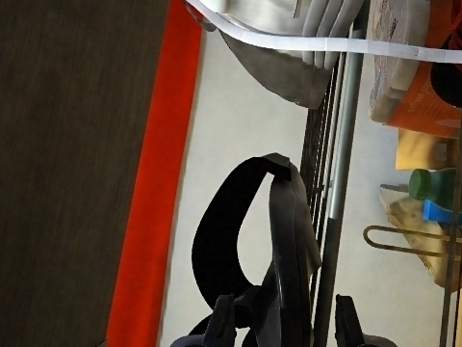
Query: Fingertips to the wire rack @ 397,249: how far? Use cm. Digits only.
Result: 40.6
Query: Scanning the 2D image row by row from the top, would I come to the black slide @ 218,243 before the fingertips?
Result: yes
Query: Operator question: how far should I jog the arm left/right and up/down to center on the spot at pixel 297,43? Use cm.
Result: 0.7 right, then 11.9 up
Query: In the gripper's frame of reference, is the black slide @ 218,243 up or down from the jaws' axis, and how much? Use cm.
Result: 2.8 down
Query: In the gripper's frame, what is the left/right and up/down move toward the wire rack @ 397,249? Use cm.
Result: 15.1 right, then 11.4 down
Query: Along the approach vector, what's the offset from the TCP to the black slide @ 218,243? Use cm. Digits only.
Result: 15.7
